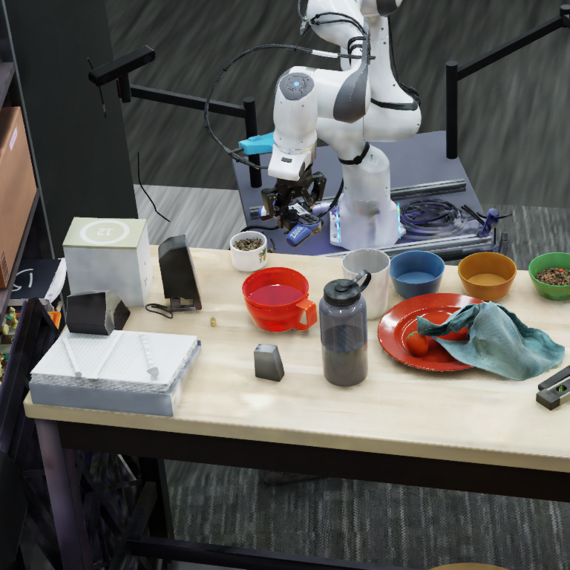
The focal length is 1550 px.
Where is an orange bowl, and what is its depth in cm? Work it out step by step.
Position in the image: (496, 277)
Endpoints: (459, 276), (514, 276)
Size in pixels = 514 - 459 = 55 px
Real size: about 11.2 cm
Distance = focal length * real size / size in pixels = 1550 * 11.2 / 55 = 315.6 cm
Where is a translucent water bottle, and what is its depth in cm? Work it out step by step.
Position in the image: (342, 349)
Endpoints: (320, 342), (367, 340)
Size in pixels = sqrt((367 - 320)^2 + (342 - 340)^2) = 47 px
Real size: about 8.9 cm
Distance = focal length * real size / size in pixels = 1550 * 8.9 / 47 = 293.5 cm
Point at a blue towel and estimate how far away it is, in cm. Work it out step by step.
Position in the image: (528, 356)
Endpoints: (446, 320), (561, 362)
Size in pixels = sqrt((561 - 446)^2 + (362 - 320)^2) = 122 px
Real size: about 23.4 cm
Distance = focal length * real size / size in pixels = 1550 * 23.4 / 122 = 297.3 cm
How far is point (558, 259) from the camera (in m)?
3.238
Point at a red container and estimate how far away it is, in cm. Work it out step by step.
Position in the image: (272, 287)
Endpoints: (246, 307), (308, 294)
Size in pixels = sqrt((308 - 246)^2 + (307 - 294)^2) = 63 px
Real size: about 13.0 cm
Distance = focal length * real size / size in pixels = 1550 * 13.0 / 63 = 319.8 cm
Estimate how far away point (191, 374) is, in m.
3.098
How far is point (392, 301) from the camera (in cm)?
323.7
